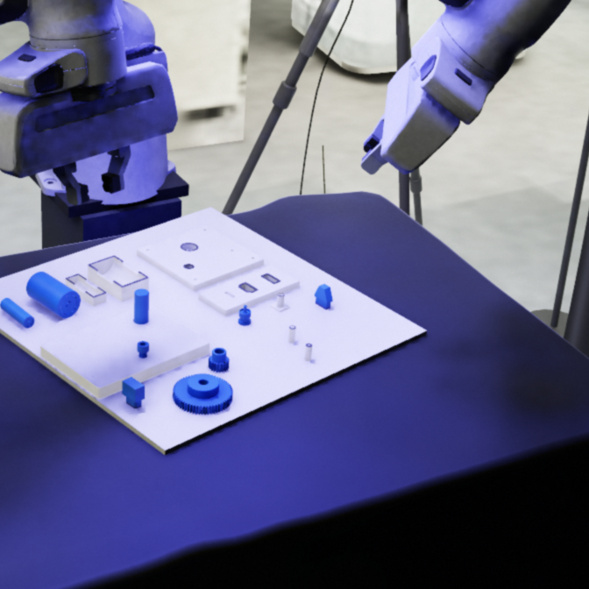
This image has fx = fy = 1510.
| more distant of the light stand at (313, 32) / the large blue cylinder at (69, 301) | the light stand |
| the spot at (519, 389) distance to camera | 5.4 ft |
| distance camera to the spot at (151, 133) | 5.0 ft |
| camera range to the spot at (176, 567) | 4.5 ft |
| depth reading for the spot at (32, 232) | 11.3 ft |
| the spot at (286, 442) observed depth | 5.0 ft |
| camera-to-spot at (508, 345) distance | 5.6 ft |
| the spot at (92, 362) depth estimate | 5.2 ft |
